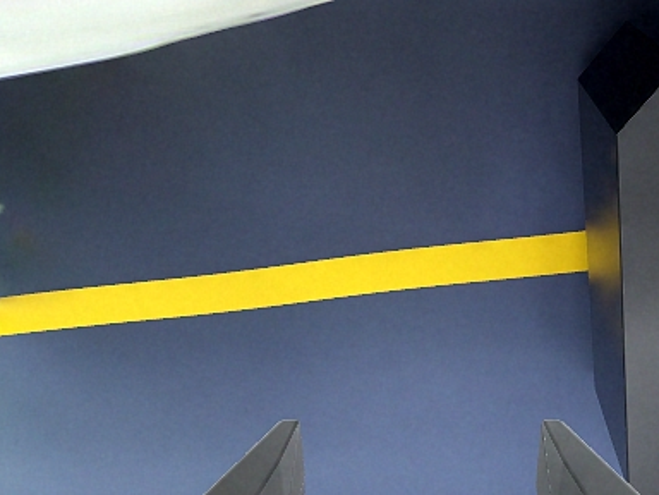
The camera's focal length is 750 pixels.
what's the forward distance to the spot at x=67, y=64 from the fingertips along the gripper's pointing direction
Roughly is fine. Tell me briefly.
I'd say 16 centimetres.

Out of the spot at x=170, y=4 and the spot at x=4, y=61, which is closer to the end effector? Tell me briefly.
The spot at x=170, y=4 is closer.

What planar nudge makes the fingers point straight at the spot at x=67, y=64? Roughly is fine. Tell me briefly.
The move is 12 centimetres left and 2 centimetres up.

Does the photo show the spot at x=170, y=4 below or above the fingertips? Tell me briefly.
The spot at x=170, y=4 appears above the fingertips in the photo.

